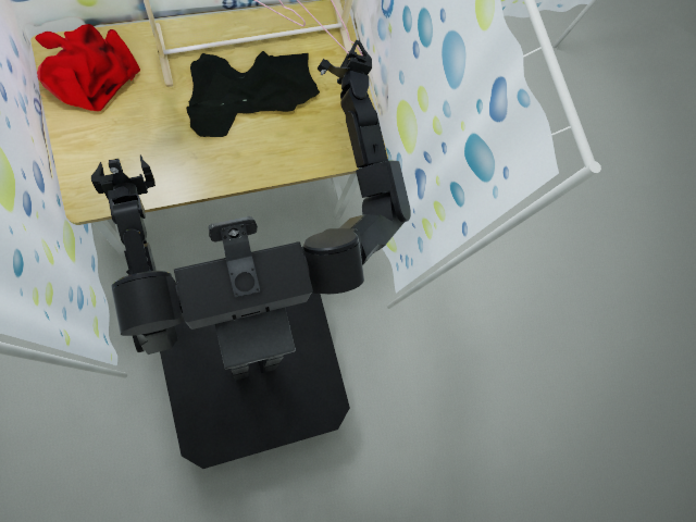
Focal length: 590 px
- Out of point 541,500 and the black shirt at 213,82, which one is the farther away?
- Point 541,500
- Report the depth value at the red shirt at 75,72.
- 1.66 metres
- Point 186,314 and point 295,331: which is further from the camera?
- Point 295,331
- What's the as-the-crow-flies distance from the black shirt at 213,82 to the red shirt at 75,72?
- 0.38 metres
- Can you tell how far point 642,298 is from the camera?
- 2.72 metres
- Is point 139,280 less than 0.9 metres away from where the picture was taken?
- No
